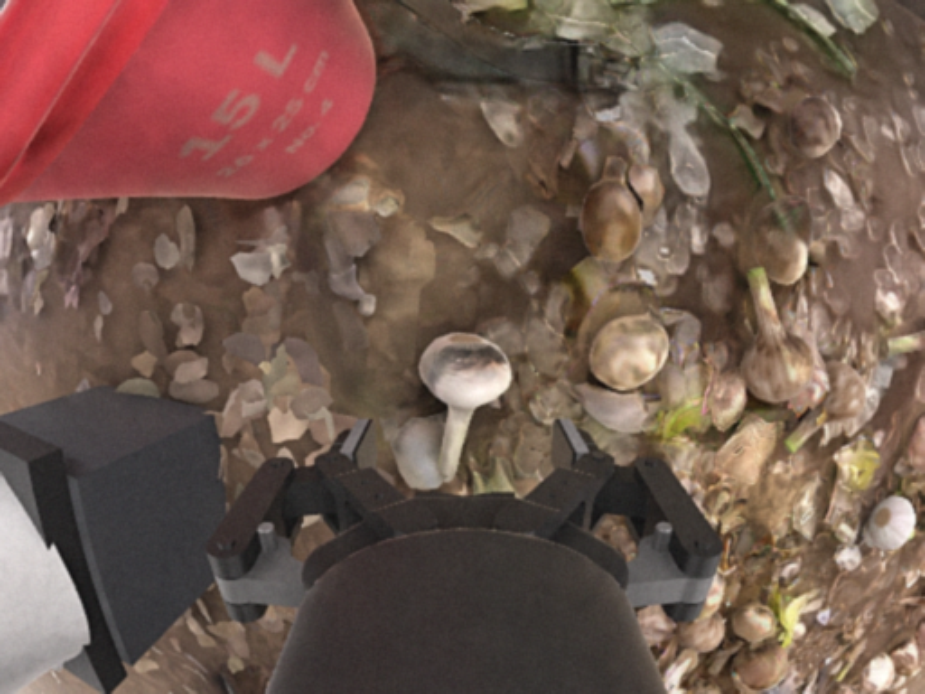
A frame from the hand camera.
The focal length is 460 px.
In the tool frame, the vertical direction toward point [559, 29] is up.
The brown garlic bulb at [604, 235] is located 5.1 in from the end effector's fingertips.
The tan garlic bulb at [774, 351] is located 7.8 in from the end effector's fingertips.
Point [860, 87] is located 16.4 in from the end effector's fingertips.
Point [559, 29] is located 10.5 in from the end effector's fingertips.
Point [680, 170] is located 8.7 in from the end effector's fingertips.
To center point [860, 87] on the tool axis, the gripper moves 12.9 in to the right and 9.4 in up.
